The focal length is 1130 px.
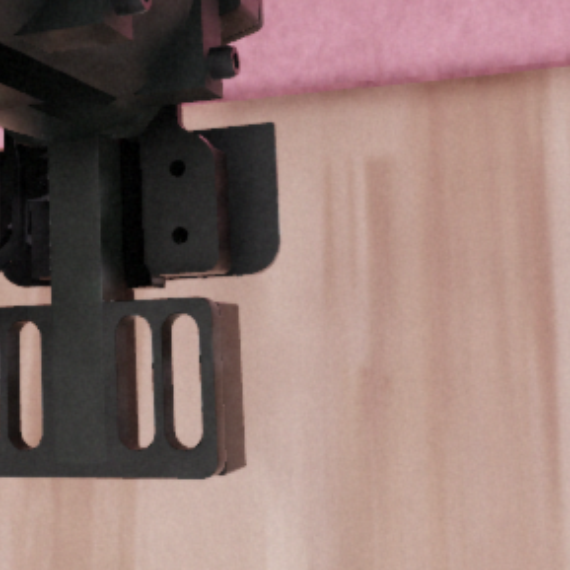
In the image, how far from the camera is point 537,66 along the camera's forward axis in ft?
0.990

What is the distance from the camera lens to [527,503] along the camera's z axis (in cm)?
29.7

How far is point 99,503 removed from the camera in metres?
0.326

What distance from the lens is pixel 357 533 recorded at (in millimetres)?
307

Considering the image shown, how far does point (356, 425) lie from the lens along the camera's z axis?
1.015ft

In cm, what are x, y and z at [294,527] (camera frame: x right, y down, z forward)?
(0.2, 6.4, 31.1)

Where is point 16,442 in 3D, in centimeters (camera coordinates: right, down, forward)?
(-4.8, 2.8, 19.9)

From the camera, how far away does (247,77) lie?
0.321 m

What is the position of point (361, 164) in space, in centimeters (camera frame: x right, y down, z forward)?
(2.1, -3.4, 31.6)

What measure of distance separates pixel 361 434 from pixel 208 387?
126 mm

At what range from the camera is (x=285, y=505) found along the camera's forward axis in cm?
31.2

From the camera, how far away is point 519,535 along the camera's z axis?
0.974ft

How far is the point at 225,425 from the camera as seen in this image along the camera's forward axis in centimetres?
19.4
